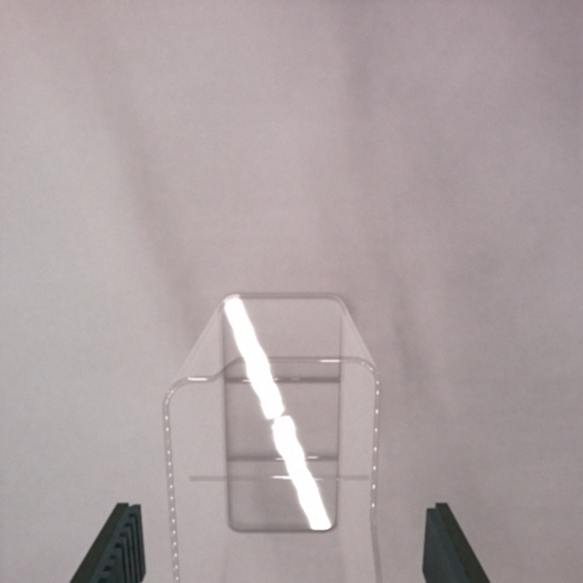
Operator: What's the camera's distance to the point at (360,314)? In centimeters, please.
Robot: The camera is 23.5 cm from the point at (360,314).
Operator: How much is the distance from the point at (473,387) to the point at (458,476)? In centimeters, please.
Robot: roughly 4.8 cm
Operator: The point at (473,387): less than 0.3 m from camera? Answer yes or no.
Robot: yes
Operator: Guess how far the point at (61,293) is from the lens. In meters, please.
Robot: It's 0.231 m away.
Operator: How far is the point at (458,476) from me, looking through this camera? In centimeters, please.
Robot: 25.5 cm from the camera.
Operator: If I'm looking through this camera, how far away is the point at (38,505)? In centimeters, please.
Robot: Roughly 25.7 cm from the viewpoint.
